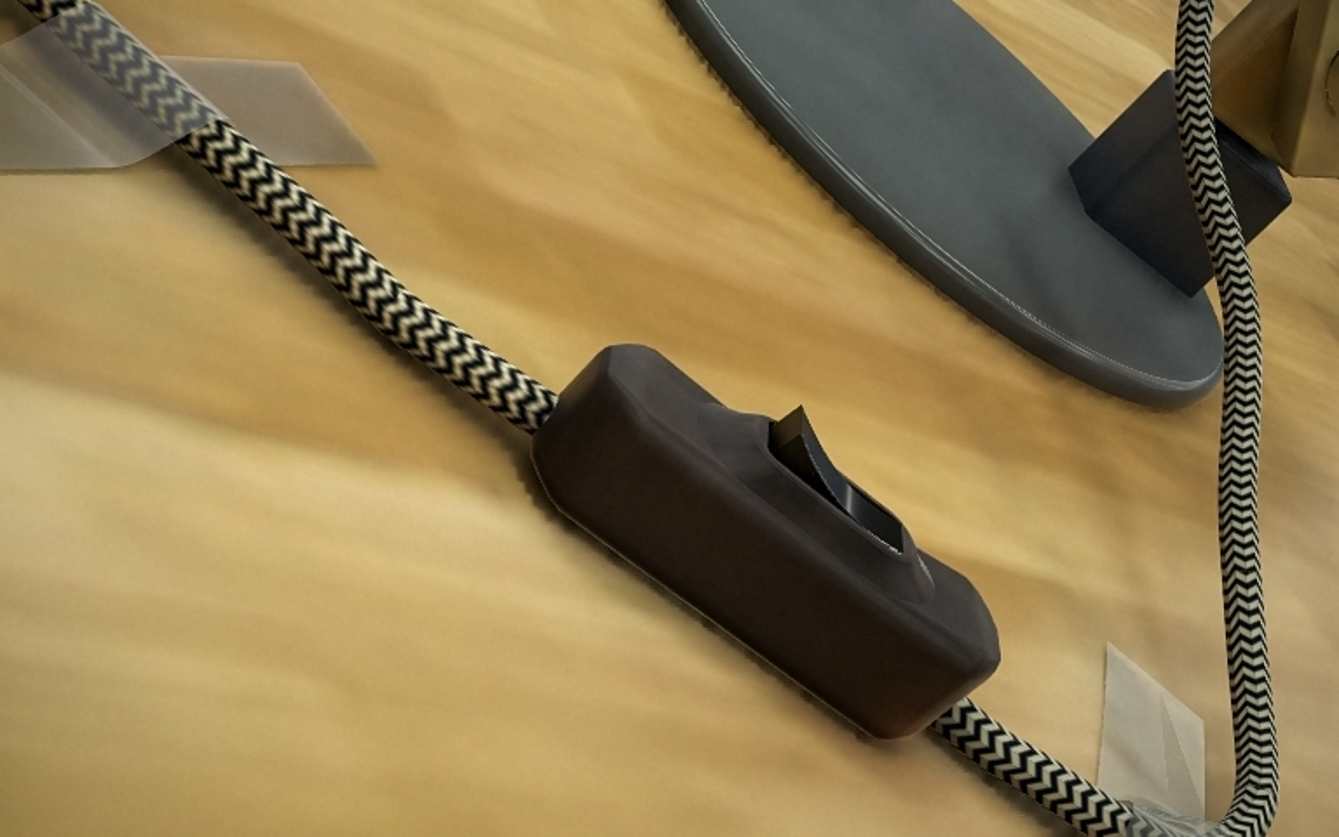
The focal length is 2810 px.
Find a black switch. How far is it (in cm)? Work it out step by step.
Location: (773, 501)
Opposite edges: (572, 380), (986, 680)
Size in the image = sqrt((986 - 572)^2 + (680 - 380)^2) = 511 px
True size ≈ 6.1 cm
Distance = focal length * true size / size in the image = 2810 * 6.1 / 511 = 33.5 cm
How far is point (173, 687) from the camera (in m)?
0.255
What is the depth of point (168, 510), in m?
0.276
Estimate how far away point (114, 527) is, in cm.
26.8
